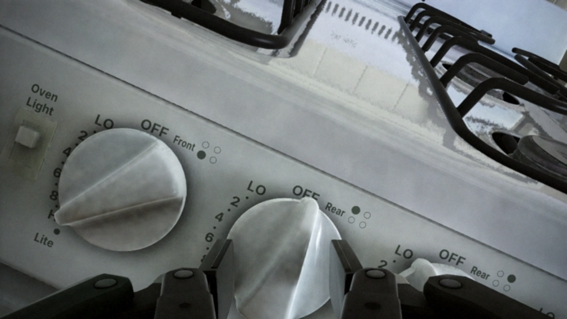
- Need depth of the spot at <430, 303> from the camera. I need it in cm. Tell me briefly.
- It's roughly 10.7 cm from the lens.
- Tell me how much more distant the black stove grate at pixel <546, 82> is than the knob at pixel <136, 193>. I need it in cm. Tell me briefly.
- Something like 17.0 cm.
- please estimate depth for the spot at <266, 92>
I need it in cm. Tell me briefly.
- 18.2 cm, roughly.
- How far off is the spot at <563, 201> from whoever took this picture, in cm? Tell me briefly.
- About 19.9 cm from the camera.
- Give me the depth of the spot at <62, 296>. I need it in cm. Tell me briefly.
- Somewhere near 10.2 cm.
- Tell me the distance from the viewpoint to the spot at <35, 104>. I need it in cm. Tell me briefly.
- Looks like 18.4 cm.
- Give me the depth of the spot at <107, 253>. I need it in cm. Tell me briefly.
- The spot at <107, 253> sits about 19.0 cm away.
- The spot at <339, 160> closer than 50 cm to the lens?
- Yes.
